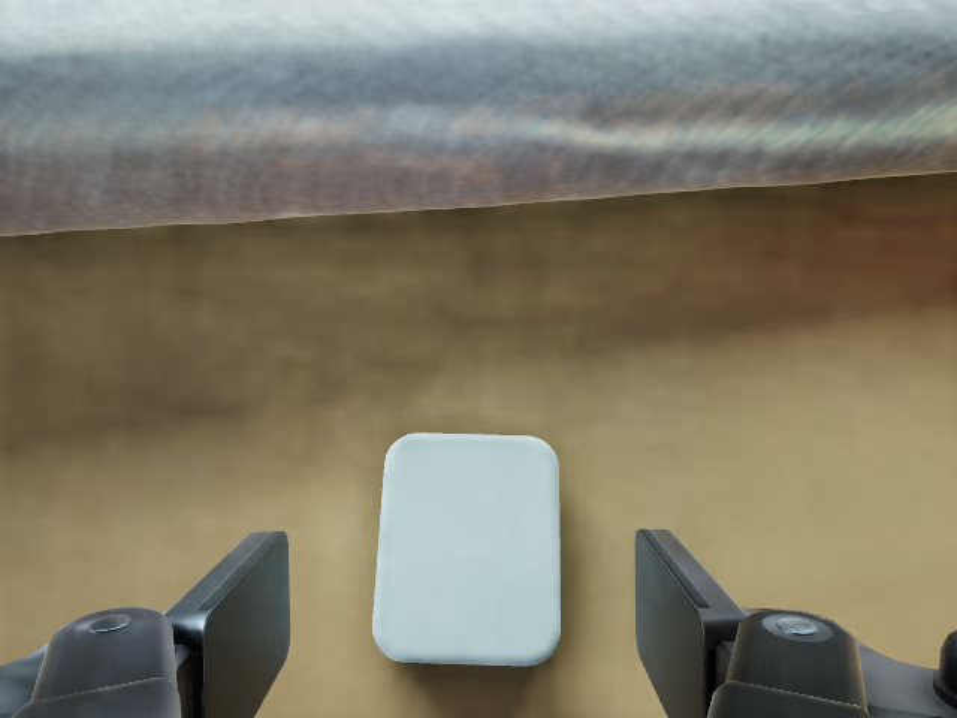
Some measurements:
[INFO] pixel 708,18 lateral side relative to the gripper: right
[INFO] offset from gripper axis to the small rounded box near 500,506 (millimetres; use signs: + is right and down): (8, -1)
[INFO] hand move to pixel 818,455 (millimetres; positive means right and down and forward): (95, -8, 70)
[INFO] pixel 881,35 offset left or right of the gripper (millimetres; positive means right): 98
